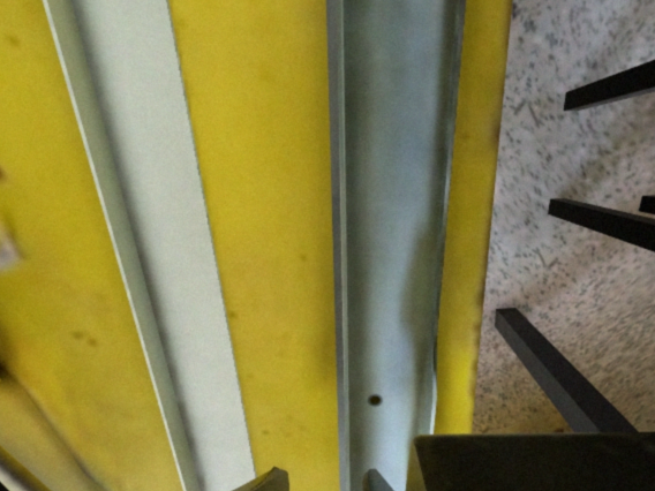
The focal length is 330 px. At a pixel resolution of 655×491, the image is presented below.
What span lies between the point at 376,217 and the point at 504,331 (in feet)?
2.083

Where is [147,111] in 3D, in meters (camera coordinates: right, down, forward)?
(-0.055, -0.040, 0.115)

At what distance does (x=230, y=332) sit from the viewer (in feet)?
0.435

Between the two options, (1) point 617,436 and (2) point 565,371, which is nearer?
(1) point 617,436

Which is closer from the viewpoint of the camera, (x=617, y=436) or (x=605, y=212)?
(x=617, y=436)

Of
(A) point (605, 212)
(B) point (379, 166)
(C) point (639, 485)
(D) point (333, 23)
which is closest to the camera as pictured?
(C) point (639, 485)

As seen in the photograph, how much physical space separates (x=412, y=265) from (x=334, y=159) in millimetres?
49

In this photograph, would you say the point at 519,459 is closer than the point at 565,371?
Yes

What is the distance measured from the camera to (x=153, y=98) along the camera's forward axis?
11.4cm

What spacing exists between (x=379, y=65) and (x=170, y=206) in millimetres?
82

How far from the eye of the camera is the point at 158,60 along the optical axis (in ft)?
0.363

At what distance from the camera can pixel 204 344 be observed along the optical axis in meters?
0.134

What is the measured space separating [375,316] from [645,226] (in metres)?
0.438

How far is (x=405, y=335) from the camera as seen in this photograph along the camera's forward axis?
4.79 inches

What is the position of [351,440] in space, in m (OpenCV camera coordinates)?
(0.011, 0.086, 0.137)

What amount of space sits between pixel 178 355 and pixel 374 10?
5.38 inches

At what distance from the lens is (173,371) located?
139 mm

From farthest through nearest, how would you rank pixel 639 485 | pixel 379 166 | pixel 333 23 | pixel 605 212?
pixel 605 212 > pixel 379 166 > pixel 333 23 > pixel 639 485

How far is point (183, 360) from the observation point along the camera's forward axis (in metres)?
0.137

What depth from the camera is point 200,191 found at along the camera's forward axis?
0.119 meters

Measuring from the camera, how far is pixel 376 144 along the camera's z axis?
107 mm

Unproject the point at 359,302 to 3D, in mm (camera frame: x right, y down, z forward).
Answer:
(12, 22, 121)
